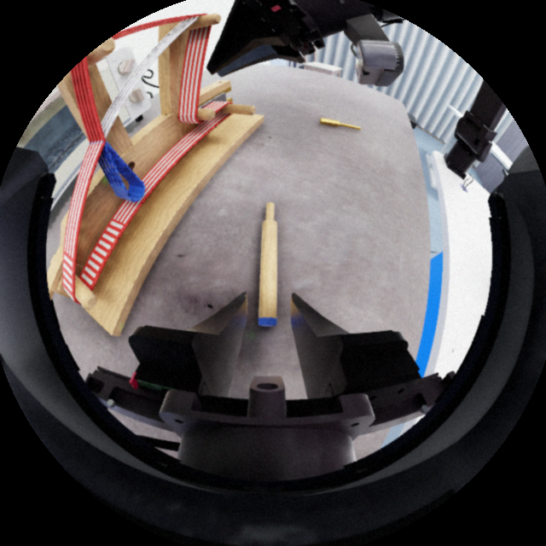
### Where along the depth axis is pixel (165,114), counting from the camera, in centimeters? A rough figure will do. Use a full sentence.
Looking through the camera, pixel (165,114) is about 15 centimeters away.

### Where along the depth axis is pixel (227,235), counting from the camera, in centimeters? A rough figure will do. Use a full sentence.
Looking through the camera, pixel (227,235) is about 18 centimeters away.

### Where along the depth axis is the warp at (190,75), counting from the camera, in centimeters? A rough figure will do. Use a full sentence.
Looking through the camera, the warp at (190,75) is about 12 centimeters away.

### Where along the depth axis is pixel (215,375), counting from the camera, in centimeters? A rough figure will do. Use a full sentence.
Looking through the camera, pixel (215,375) is about 8 centimeters away.

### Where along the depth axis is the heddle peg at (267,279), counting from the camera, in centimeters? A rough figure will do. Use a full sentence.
Looking through the camera, the heddle peg at (267,279) is about 16 centimeters away.

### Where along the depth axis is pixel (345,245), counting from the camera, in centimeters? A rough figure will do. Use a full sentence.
Looking through the camera, pixel (345,245) is about 18 centimeters away.

